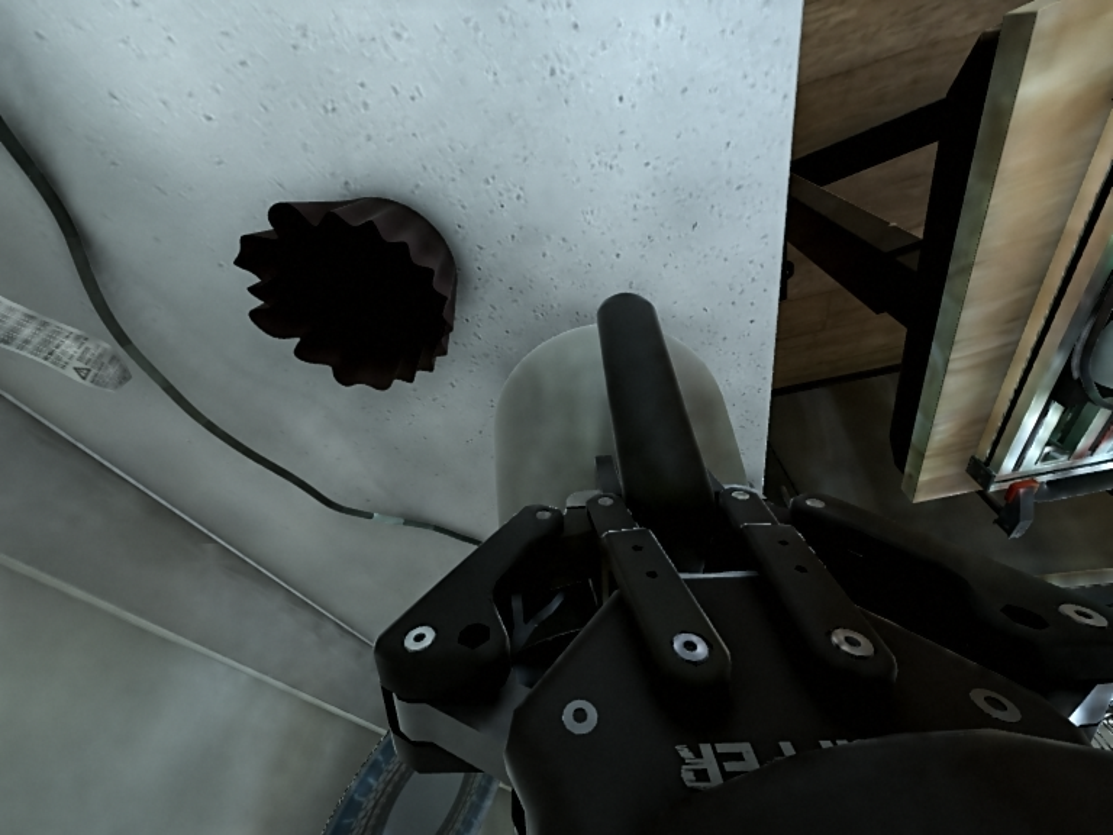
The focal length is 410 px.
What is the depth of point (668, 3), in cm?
19.6
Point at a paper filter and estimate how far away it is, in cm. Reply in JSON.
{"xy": [313, 255], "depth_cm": 26.6}
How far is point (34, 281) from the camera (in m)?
0.286
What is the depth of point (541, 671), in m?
0.203
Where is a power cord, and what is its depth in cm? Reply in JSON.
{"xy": [90, 286], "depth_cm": 27.1}
